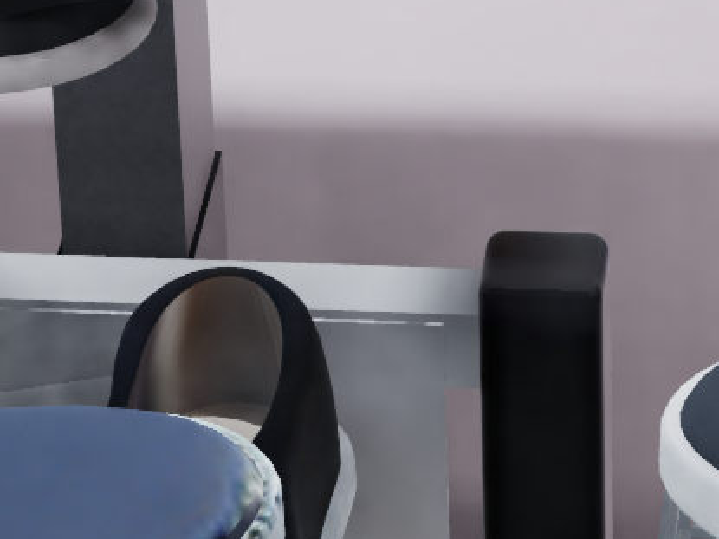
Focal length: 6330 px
The distance from the camera to the spot at pixel (120,200) is 2.28 metres.
Judging by eye, the spot at pixel (66,474) is 1.42 metres from the camera.
From the viewpoint of this photo, the spot at pixel (285,427) is 1.73 metres away.
